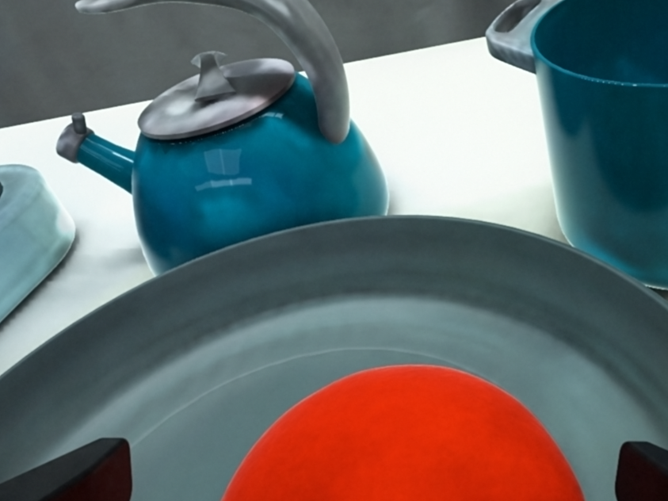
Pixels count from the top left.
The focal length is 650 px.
the surface at (607, 69) depth: 27.2 cm.
the surface at (293, 380) distance from the surface at (183, 28): 88.0 cm.
shallower of the surface at (316, 307) and the surface at (183, 28): The surface at (316, 307).
depth margin the surface at (101, 403) over the surface at (589, 398): 6.5 cm.
the surface at (587, 445) z-depth: 17.9 cm.
